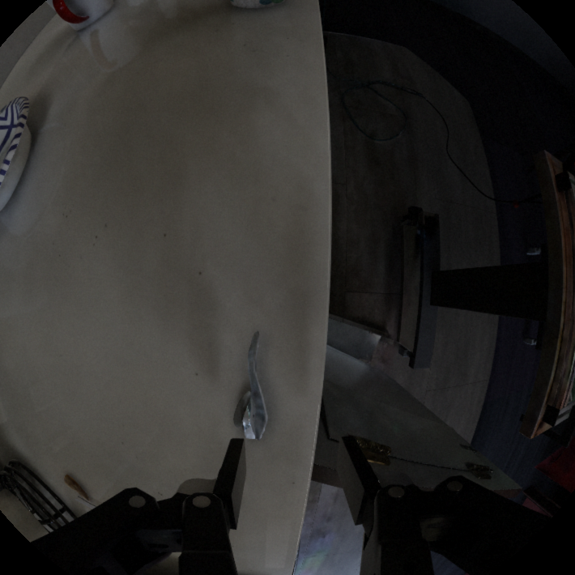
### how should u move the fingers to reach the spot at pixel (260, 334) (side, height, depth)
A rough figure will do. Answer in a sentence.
Move 1 inch left, 2 inches up and 1 inch forward.

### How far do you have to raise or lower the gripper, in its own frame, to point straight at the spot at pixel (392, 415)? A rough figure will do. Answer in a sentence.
The TCP, moving up or down in gripper coordinates to center on the spot at pixel (392, 415), needs to go 5 inches down.

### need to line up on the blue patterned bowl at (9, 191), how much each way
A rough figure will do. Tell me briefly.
11 inches left and 6 inches up, roughly.

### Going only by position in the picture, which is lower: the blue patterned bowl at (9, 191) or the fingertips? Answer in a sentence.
In the picture, the fingertips appear lower than the blue patterned bowl at (9, 191).

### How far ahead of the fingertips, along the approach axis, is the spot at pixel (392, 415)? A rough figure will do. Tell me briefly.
About 10 inches.

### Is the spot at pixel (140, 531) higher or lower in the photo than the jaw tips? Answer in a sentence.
The spot at pixel (140, 531) is lower in the photo.

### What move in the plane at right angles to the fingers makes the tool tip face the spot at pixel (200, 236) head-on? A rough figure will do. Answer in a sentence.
Move 2 inches left and 4 inches up to align with the spot at pixel (200, 236).

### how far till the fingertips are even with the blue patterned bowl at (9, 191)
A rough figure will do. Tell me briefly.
Around 1 inch forward.

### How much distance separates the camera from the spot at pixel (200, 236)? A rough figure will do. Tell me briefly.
About 5 inches from the camera.

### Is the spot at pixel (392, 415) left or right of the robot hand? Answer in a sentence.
It's right for the spot at pixel (392, 415).

